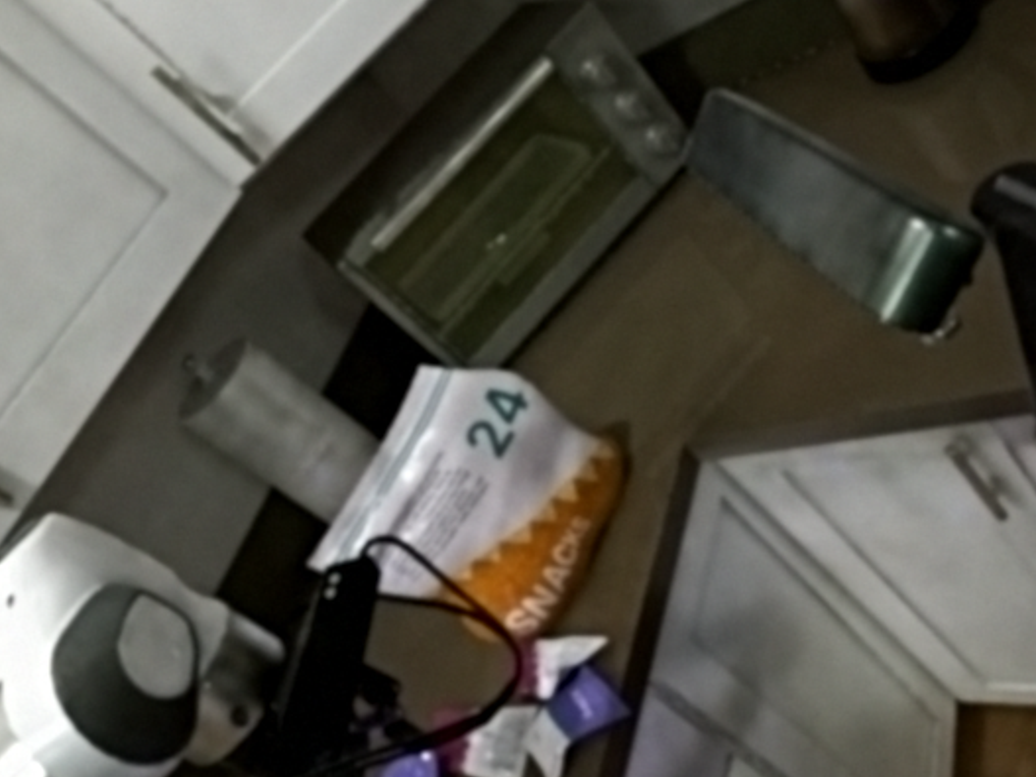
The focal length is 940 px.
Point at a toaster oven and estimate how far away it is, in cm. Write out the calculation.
Location: (500, 191)
Opposite edges: (386, 314), (632, 56)
Apparent size = √((632 - 386)² + (314 - 56)²) = 356 px
Actual size ≈ 47.7 cm
Distance from the camera = focal length × actual size / apparent size = 940 × 47.7 / 356 = 125.9 cm
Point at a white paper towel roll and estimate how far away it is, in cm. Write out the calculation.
Location: (299, 433)
Opposite edges: (243, 464), (300, 381)
Apparent size = √((300 - 243)² + (464 - 381)²) = 101 px
Actual size ≈ 12.5 cm
Distance from the camera = focal length × actual size / apparent size = 940 × 12.5 / 101 = 116.3 cm
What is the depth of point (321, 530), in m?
1.358
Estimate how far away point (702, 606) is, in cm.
101.9
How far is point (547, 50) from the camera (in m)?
1.211
